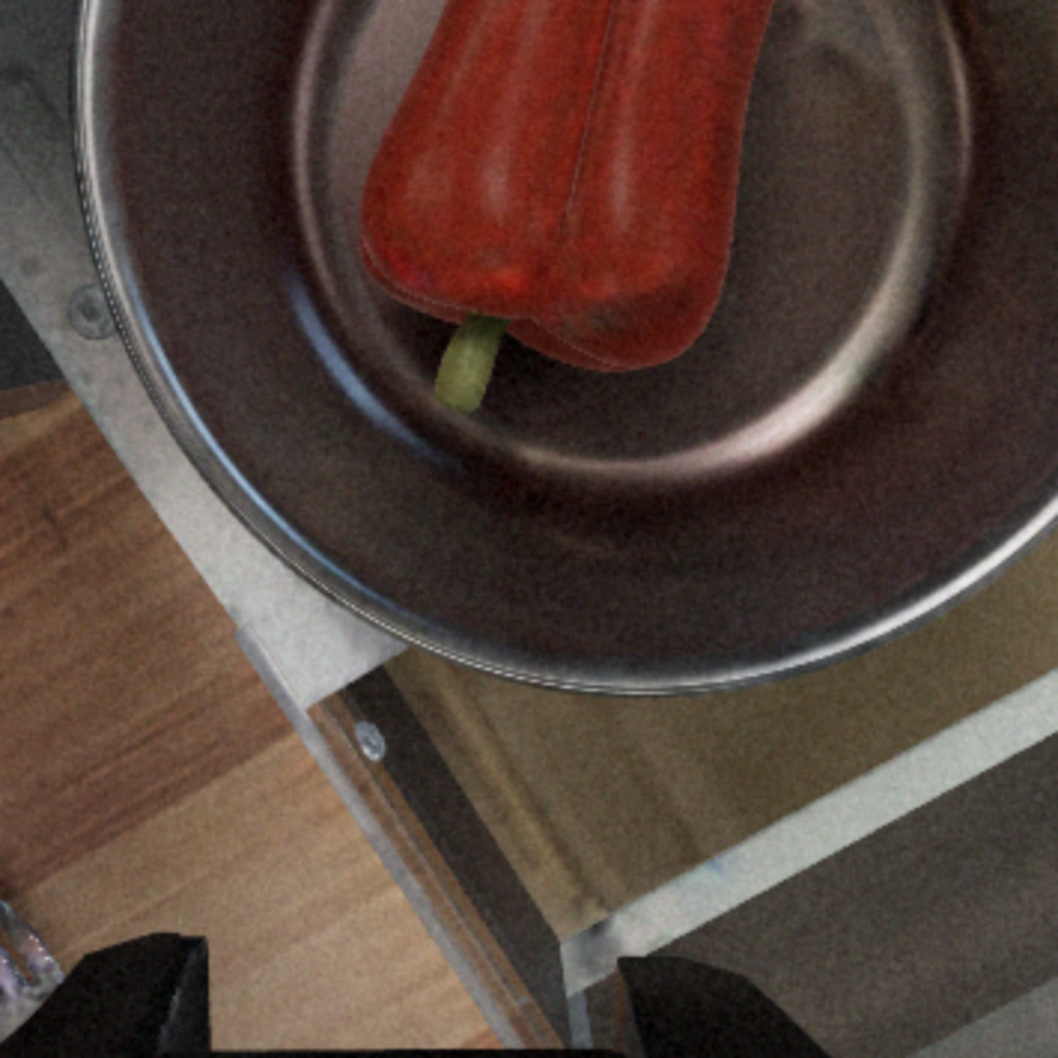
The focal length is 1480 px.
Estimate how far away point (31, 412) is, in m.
0.22
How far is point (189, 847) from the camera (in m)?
0.24
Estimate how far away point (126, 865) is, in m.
0.24
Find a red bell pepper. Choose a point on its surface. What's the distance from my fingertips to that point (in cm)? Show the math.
Where the fingertips would meet: at (416, 1048), depth ≈ 14.7 cm
Red bell pepper: at (579, 195), depth ≈ 15.6 cm
Forward = object depth - fingertip depth = 15.6 - 14.7 = 0.9 cm
Right of the fingertips ≈ 1.7 cm
Down from the fingertips ≈ -8.7 cm
Straight-line distance = sqrt(forward^2 + right^2 + down^2) = sqrt(0.9^2 + 1.7^2 + (-8.7)^2) = 8.9 cm
